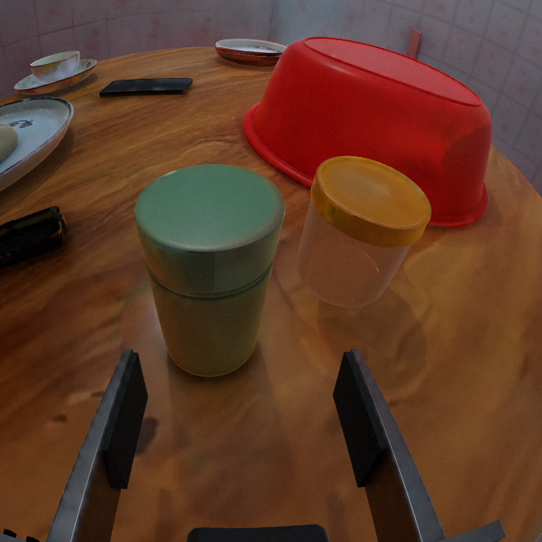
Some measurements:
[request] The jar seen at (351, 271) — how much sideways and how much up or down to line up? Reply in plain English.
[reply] Move 7.7 cm right and 0.7 cm up to align with the jar seen at (351, 271).
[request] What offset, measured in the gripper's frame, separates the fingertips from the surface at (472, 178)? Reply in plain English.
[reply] Estimate: 28.2 cm right, 6.4 cm up and 23.5 cm forward.
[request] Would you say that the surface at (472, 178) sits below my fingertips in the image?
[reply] No.
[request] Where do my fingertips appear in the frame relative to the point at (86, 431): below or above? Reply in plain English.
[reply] In the frame, the fingertips are above the point at (86, 431).
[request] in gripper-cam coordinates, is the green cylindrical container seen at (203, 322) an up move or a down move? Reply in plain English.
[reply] The answer is up.
